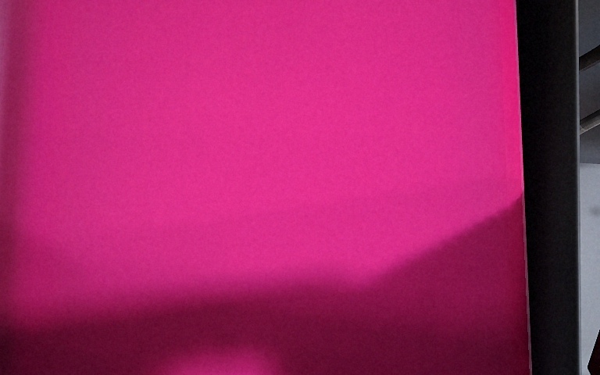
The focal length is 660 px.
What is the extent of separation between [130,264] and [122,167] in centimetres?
1.3

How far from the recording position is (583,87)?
489 millimetres

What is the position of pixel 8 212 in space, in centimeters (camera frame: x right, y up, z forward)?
(-3.8, -0.3, 8.5)

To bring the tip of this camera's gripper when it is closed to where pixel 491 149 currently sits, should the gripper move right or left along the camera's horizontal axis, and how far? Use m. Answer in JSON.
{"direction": "right", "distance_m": 0.031}

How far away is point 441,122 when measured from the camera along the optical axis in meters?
0.087

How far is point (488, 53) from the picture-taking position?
8.8cm

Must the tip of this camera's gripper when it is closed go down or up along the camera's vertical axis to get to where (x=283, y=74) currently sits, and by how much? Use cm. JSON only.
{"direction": "up", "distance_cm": 2.1}

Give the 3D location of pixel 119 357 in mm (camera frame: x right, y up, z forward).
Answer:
(-23, -21, 83)

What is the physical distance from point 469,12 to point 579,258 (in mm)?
44

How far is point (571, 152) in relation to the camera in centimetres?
10.5

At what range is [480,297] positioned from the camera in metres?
0.084

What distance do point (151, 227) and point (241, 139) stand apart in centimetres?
1.6

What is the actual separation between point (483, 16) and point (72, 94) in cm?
5.6

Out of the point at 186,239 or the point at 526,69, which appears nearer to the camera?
the point at 186,239

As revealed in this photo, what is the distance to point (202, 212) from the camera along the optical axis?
0.280 feet

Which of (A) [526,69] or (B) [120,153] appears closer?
(B) [120,153]

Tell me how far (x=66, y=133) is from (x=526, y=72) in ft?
0.236

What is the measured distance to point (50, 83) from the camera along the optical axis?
8.8 centimetres

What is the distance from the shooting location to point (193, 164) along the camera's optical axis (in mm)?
86

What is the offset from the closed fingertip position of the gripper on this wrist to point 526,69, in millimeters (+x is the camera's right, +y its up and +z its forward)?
(44, 26, 16)

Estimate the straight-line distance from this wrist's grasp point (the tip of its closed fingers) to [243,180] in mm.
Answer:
9

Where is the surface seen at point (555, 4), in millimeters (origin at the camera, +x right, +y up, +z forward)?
(42, 30, 108)

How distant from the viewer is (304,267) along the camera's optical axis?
8.4cm
